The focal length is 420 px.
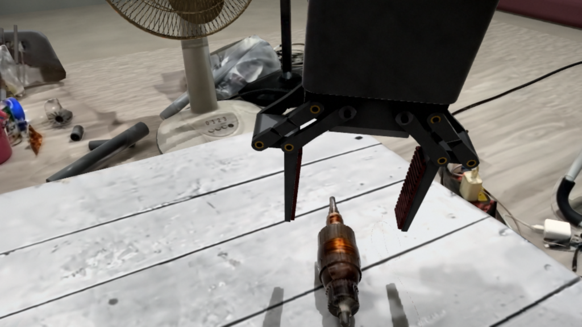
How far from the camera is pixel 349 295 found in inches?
12.09

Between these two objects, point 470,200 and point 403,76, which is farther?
point 470,200

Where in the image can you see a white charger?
[560,231]

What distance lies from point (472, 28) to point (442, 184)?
73.2cm

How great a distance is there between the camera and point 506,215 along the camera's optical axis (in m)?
0.83

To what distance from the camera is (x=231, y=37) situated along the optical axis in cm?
211.9

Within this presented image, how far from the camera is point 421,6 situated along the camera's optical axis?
208mm

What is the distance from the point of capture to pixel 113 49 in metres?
1.99

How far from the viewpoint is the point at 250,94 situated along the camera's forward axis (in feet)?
4.66

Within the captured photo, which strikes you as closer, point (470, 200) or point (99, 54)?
point (470, 200)

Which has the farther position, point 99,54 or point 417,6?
point 99,54

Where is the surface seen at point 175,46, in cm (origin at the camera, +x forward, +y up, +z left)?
(201.1, 55.9, 55.1)

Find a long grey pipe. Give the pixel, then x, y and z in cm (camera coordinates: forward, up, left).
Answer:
(141, 131), at (112.3, 8.4, 39.8)

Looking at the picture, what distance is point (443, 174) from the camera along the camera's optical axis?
91.9 cm

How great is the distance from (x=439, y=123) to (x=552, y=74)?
1549 mm

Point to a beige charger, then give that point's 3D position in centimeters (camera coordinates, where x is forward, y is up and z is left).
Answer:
(471,176), at (83.6, -2.6, -35.7)

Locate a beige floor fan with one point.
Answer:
(194, 131)

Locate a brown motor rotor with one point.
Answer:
[339,276]

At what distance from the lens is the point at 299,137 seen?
271 millimetres

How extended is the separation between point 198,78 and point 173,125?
14.9 cm

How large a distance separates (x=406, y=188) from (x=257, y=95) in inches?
44.50

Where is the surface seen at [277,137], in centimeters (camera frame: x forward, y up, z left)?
(27.2, 1.7, 0.9)
